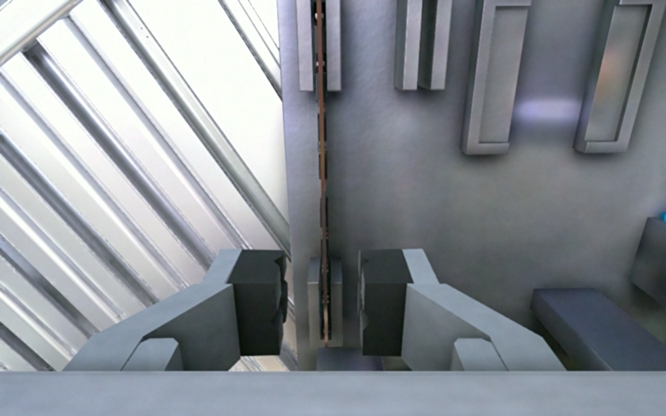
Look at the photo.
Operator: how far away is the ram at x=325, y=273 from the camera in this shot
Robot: The camera is 153 millimetres from the ram at x=325, y=273.
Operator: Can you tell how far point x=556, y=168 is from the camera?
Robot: Looks like 168 millimetres.
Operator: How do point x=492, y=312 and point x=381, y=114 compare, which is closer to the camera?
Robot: Point x=492, y=312 is closest.
